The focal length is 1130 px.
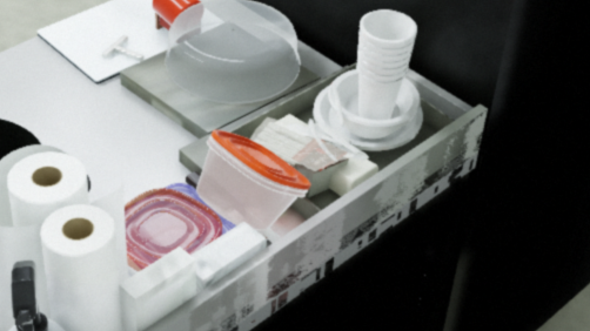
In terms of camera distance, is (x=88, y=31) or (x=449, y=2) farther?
(x=88, y=31)

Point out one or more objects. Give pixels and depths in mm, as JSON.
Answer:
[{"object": "plastic container", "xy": [227, 173], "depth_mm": 1694}, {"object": "white box", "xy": [155, 290], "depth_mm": 1502}, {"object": "grey flat slab", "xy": [156, 89], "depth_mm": 2031}, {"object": "clear microwave cover", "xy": [205, 46], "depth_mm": 2017}]

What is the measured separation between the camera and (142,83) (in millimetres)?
2041

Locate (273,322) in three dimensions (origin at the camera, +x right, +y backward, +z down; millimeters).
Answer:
(-34, -1775, 245)

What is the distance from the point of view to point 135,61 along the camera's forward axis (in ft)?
6.966

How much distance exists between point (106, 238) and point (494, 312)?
1.358m

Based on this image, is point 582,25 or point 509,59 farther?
point 582,25

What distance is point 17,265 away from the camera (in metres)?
1.347

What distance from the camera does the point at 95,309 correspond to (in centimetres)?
146.3

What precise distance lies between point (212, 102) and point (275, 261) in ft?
1.379

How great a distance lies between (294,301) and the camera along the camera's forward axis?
1789mm

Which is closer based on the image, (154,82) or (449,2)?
(449,2)

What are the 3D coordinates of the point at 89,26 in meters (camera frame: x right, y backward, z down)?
(-0.397, -2.198, -0.270)

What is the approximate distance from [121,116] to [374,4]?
497 mm

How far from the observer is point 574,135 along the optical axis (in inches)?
92.18

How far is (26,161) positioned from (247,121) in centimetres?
49.4

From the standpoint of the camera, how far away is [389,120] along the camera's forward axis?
6.118 feet

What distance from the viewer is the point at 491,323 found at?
2586 mm
